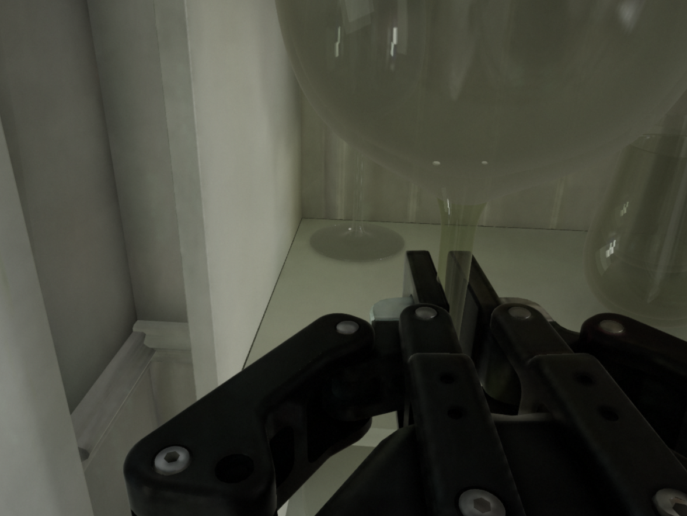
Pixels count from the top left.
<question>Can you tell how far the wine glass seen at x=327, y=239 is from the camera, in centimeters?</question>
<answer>Around 47.2 centimeters.</answer>
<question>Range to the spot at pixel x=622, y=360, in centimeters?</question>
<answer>The camera is 11.6 centimeters from the spot at pixel x=622, y=360.</answer>
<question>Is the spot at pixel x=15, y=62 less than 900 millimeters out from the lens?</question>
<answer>Yes.</answer>
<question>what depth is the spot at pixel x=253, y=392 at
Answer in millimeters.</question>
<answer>Approximately 99 millimeters.</answer>
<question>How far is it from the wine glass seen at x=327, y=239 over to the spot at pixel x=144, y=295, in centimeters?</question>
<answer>My estimate is 25.5 centimeters.</answer>
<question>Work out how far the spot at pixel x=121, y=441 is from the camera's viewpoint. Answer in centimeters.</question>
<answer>Estimated at 57.6 centimeters.</answer>
